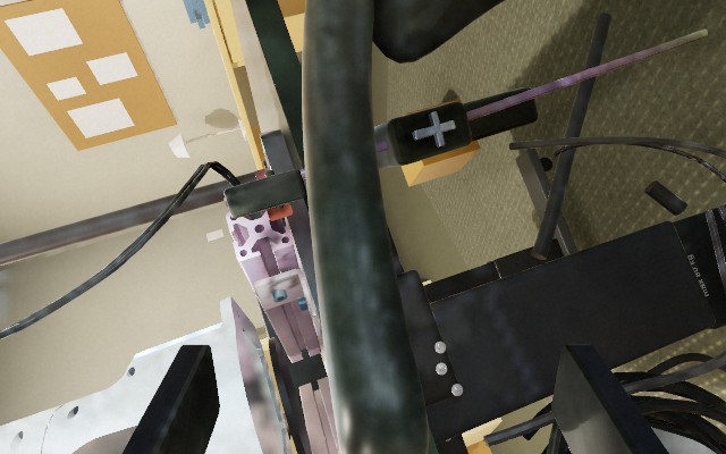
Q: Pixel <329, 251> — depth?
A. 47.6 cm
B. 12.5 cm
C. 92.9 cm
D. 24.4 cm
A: B. 12.5 cm
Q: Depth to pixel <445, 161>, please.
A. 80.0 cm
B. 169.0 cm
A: B. 169.0 cm
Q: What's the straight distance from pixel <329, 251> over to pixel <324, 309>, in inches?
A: 0.6 in
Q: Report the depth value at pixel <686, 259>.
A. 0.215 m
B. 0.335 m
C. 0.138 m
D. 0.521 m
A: B. 0.335 m
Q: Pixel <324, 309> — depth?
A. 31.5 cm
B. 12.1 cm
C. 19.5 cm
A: B. 12.1 cm
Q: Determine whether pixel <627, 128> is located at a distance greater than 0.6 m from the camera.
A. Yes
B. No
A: A. Yes
